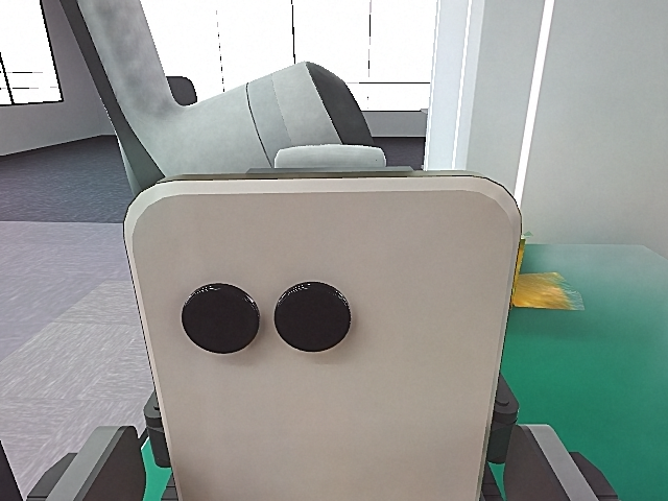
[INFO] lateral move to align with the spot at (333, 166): Right by 0.2cm.
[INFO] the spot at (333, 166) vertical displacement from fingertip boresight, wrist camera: Up by 3.7cm.
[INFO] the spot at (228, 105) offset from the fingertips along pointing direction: 22.7cm.
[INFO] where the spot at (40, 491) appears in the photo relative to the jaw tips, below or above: Below.
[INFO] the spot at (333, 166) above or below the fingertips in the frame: Above.
